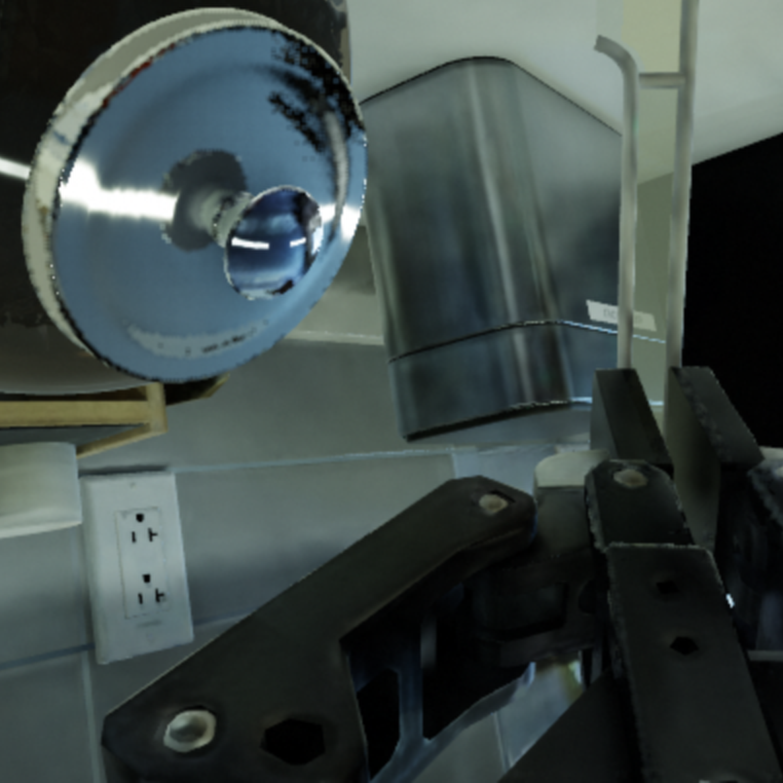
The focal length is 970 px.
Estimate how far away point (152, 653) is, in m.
0.625
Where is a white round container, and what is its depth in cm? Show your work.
Position in the image: (36, 505)
Edges: (6, 446), (15, 535)
Size in the image = √((15 - 6)² + (535 - 446)²) = 89 px
True size ≈ 4.6 cm
Depth = focal length × true size / size in the image = 970 × 4.6 / 89 = 50.1 cm
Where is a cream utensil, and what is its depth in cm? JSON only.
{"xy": [653, 36], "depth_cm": 15.8}
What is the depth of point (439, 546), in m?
0.112
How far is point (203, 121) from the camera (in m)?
0.302
